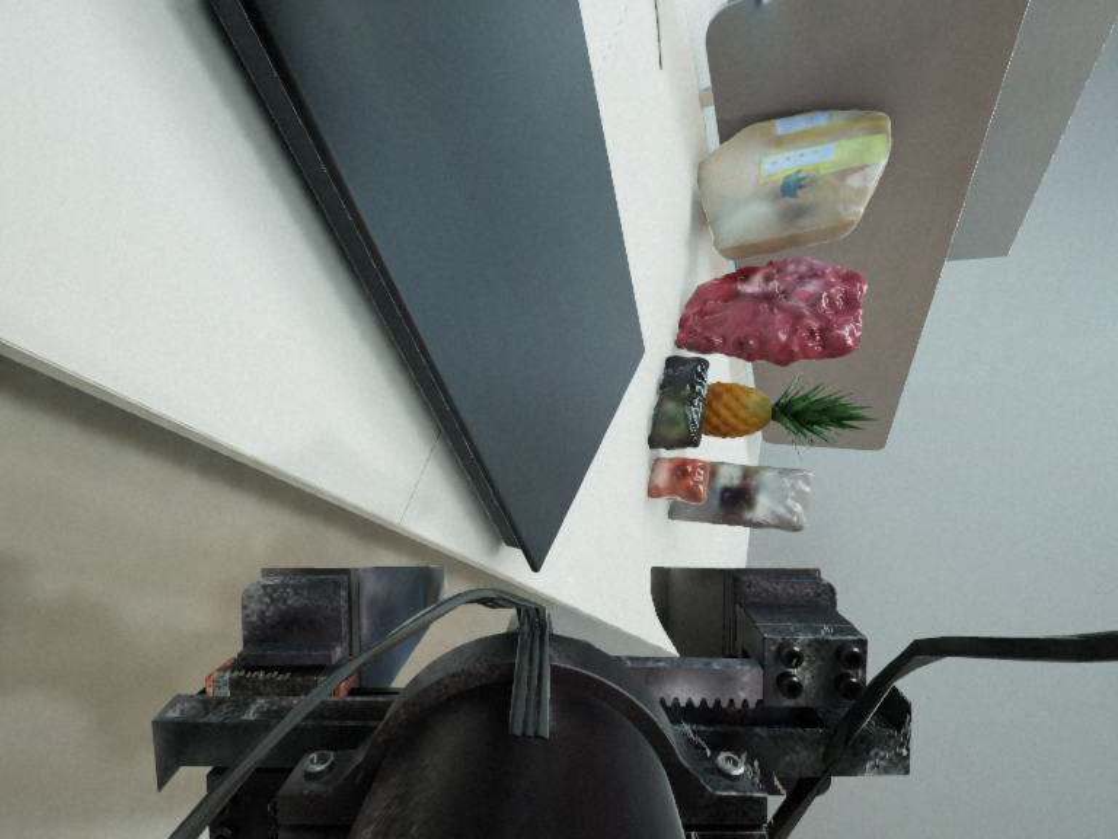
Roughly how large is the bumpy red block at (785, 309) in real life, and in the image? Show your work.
True size ≈ 20.3 cm
Endpoints: (690, 297), (861, 320)
Size in pixels = √((861 − 690)² + (320 − 297)²) = 173 px
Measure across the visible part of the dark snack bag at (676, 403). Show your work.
True size ≈ 5.5 cm
Endpoints: (656, 400), (704, 407)
Size in pixels = √((704 − 656)² + (407 − 400)²) = 49 px
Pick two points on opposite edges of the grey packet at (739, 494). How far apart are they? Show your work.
True size ≈ 8.1 cm
Endpoints: (737, 525), (743, 464)
Size in pixels = √((743 − 737)² + (525 − 464)²) = 61 px
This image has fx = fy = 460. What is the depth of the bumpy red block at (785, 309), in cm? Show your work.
Distance from the camera = focal length × true size ÷ size in pixels = 460 × 20.3 ÷ 173 = 54.0 cm
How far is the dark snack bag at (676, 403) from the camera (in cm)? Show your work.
Distance from the camera = focal length × true size ÷ size in pixels = 460 × 5.5 ÷ 49 = 51.6 cm
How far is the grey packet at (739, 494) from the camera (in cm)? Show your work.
Distance from the camera = focal length × true size ÷ size in pixels = 460 × 8.1 ÷ 61 = 61.1 cm
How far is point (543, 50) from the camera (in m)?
0.261
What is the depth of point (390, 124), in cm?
16.9
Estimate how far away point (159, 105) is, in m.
0.137
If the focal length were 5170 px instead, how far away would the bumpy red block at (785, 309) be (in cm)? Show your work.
Distance from the camera = focal length × true size ÷ size in pixels = 5170 × 20.3 ÷ 173 = 606.7 cm
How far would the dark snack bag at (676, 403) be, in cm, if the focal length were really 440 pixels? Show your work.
Distance from the camera = focal length × true size ÷ size in pixels = 440 × 5.5 ÷ 49 = 49.4 cm
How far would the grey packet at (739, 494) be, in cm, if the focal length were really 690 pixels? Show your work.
Distance from the camera = focal length × true size ÷ size in pixels = 690 × 8.1 ÷ 61 = 91.6 cm
